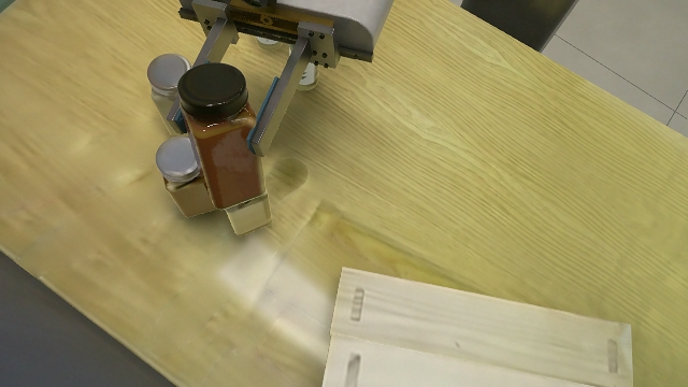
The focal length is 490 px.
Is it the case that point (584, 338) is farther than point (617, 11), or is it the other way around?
point (617, 11)

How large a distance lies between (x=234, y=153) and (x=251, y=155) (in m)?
0.01

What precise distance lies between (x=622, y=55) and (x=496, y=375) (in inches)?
62.36

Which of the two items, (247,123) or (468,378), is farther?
(468,378)

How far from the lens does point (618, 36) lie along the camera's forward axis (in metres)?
1.66

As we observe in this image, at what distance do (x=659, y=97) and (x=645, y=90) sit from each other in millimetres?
47

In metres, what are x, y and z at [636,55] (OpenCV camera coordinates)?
(0.970, -0.457, 1.631)

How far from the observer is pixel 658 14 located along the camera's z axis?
1.71 m

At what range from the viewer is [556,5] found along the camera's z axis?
649 mm

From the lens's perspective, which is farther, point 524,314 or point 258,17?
point 524,314

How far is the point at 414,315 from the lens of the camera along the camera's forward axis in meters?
0.47

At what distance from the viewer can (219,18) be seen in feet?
1.20

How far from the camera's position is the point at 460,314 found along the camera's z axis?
47.6 cm

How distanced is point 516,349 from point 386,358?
0.15m

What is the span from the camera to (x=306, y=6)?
348 millimetres

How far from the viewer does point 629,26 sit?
1.67 m

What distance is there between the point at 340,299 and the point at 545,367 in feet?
0.67

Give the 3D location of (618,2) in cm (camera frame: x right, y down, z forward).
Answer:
(95.3, -66.2, 171.0)

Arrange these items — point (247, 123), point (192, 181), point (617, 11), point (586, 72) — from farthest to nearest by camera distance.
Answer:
point (617, 11)
point (586, 72)
point (192, 181)
point (247, 123)

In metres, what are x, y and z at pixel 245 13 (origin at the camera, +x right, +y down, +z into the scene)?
(-0.075, -0.137, 0.374)

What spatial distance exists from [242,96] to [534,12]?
52.8 cm

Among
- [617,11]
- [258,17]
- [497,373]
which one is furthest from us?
[617,11]

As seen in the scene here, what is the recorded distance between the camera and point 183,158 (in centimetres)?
45.2
